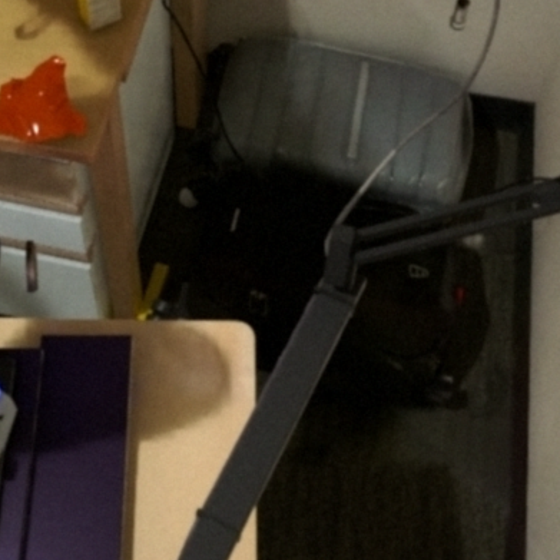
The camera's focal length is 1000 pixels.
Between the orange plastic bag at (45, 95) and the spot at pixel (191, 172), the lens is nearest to the orange plastic bag at (45, 95).
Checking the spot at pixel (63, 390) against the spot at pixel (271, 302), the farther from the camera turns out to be the spot at pixel (271, 302).
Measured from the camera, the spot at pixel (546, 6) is 2.02m away.
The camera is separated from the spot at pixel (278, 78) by 2.10m.
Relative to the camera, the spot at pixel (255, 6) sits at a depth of 2.14m.
